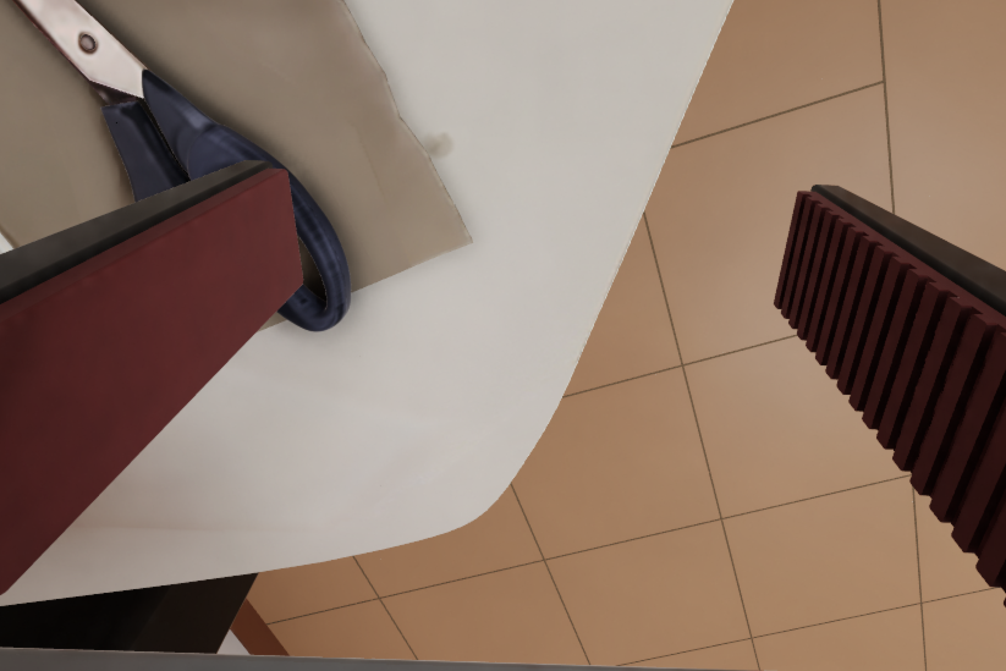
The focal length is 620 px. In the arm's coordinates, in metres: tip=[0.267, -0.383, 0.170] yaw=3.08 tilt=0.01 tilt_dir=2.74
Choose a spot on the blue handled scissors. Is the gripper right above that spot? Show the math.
Blue handled scissors: pixel (60, 25)
Where the gripper would land: (546, 123)
Gap right in the picture ~ -0.162 m
Gap up in the picture ~ 0.027 m
Picture right, in the arm's axes = (cos(yaw), sin(yaw)) = (cos(3.08), sin(3.08)) = (-0.998, 0.062)
Picture up, in the arm's axes = (-sin(yaw), cos(yaw)) = (-0.062, -0.998)
Move = gap right * picture right + gap up * picture up = -0.162 * (-0.998, 0.062) + 0.027 * (-0.062, -0.998) = (0.160, -0.037) m
Goal = tip + move = (0.267, -0.383) + (0.160, -0.037) = (0.427, -0.420) m
Distance to move = sqrt(0.160**2 + (-0.037)**2) = 0.164 m
Lined up (within 0.02 m)? 0.164 >= 0.02, so no
